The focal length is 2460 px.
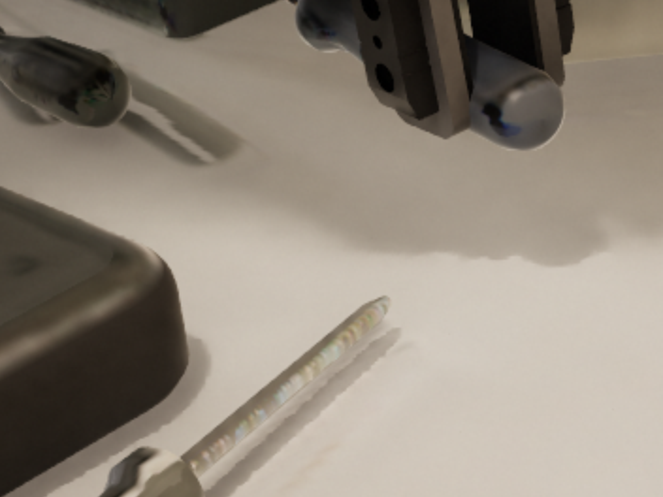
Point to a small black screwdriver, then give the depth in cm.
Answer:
(63, 83), 61.0 cm

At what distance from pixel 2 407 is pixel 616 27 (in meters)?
0.20

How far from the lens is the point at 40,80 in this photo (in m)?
0.62

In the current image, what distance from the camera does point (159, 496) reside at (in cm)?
44.0

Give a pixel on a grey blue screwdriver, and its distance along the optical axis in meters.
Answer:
(528,98), 0.493 meters

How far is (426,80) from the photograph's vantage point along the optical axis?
1.631ft

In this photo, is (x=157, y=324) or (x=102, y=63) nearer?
(x=157, y=324)

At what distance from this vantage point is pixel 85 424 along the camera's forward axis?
1.560 ft

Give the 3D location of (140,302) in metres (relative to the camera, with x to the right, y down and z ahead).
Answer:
(-0.037, 0.010, 0.480)

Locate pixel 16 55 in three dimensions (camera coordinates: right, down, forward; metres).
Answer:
(-0.080, -0.049, 0.628)

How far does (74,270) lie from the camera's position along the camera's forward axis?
48.5 centimetres

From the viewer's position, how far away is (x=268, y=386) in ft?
1.56

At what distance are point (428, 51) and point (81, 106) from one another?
13.8 centimetres

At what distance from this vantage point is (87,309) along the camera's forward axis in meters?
0.47

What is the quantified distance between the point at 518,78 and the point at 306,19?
0.229ft

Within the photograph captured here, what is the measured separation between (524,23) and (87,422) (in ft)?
0.40

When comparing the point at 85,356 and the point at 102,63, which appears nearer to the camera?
the point at 85,356

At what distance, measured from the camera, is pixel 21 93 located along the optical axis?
62.6 centimetres
